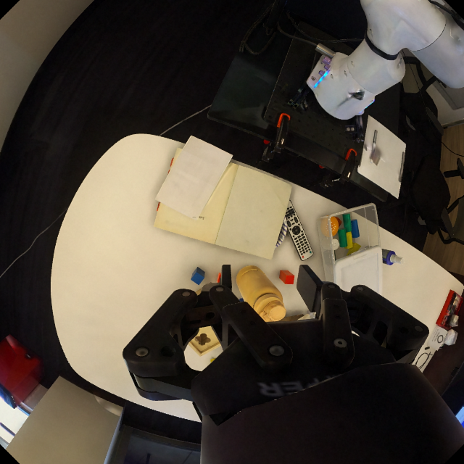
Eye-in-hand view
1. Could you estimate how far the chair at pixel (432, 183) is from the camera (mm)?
1072 mm
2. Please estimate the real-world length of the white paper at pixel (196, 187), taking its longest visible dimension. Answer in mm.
217 mm
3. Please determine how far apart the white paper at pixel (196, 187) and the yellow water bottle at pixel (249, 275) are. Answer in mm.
291 mm
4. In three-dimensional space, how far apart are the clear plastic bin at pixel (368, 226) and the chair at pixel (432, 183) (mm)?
1132 mm
